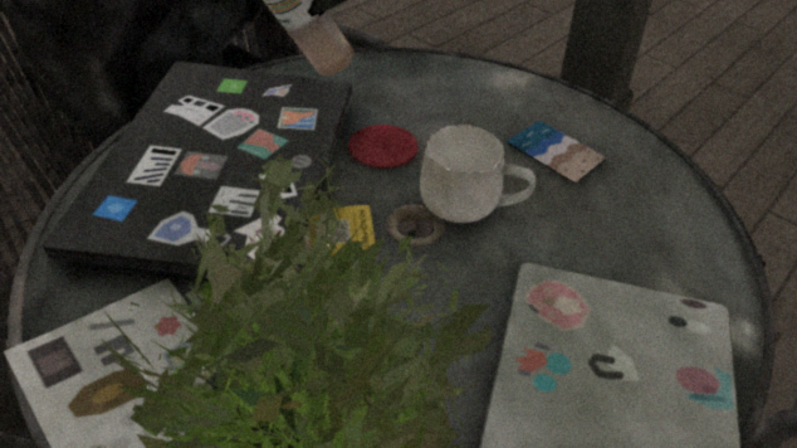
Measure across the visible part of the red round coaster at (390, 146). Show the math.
Physical size ≈ 8.9 cm
Edges: (348, 146), (418, 146)
Size in the image = 418 - 348 = 70 px
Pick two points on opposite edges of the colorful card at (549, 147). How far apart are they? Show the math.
Physical size ≈ 11.2 cm
Edges: (521, 132), (591, 171)
Size in the image = √((591 - 521)² + (171 - 132)²) = 80 px
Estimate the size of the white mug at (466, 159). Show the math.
Physical size ≈ 11.1 cm
Edges: (452, 126), (490, 213)
Size in the image = √((490 - 452)² + (213 - 126)²) = 95 px
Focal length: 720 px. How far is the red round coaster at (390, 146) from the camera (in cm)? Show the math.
Depth = focal length · physical size / size in the image = 720 · 8.9 / 70 = 91.5 cm
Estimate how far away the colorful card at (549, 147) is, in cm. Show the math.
Depth = focal length · physical size / size in the image = 720 · 11.2 / 80 = 100.8 cm
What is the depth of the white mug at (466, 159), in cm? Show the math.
Depth = focal length · physical size / size in the image = 720 · 11.1 / 95 = 84.1 cm
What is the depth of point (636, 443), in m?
0.620
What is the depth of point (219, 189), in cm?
80.5
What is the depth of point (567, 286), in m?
0.752
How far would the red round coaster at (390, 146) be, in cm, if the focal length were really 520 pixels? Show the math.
Depth = focal length · physical size / size in the image = 520 · 8.9 / 70 = 66.1 cm
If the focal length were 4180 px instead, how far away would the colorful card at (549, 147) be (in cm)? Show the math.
Depth = focal length · physical size / size in the image = 4180 · 11.2 / 80 = 585.2 cm
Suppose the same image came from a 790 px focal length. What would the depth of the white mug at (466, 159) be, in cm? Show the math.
Depth = focal length · physical size / size in the image = 790 · 11.1 / 95 = 92.3 cm
